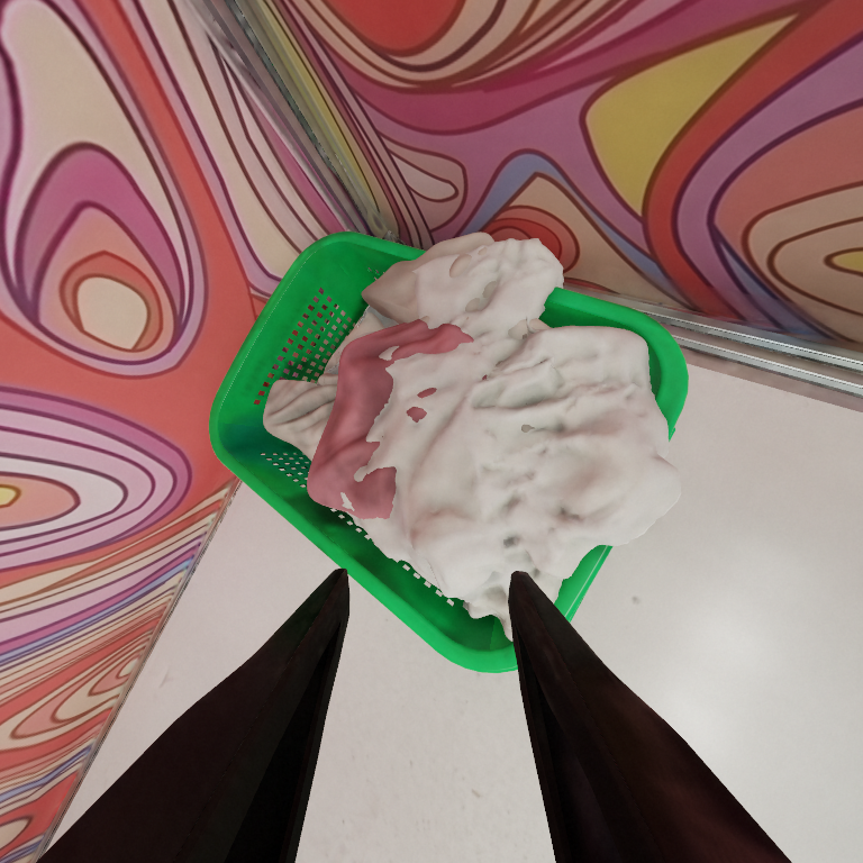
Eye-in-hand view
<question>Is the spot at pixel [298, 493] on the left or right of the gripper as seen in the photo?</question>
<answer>Left</answer>
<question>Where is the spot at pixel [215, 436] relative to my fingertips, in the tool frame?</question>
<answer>8.6 inches left, 1.9 inches down, 8.0 inches forward</answer>
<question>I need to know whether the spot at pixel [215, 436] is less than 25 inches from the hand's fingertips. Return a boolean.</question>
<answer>True</answer>
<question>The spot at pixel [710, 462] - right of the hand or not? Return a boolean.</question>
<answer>True</answer>
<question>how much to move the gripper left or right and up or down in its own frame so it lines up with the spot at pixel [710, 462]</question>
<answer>9.2 inches right, 1.8 inches down</answer>
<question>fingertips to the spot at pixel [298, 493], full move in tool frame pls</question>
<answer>4.9 inches left, 3.3 inches down, 6.3 inches forward</answer>
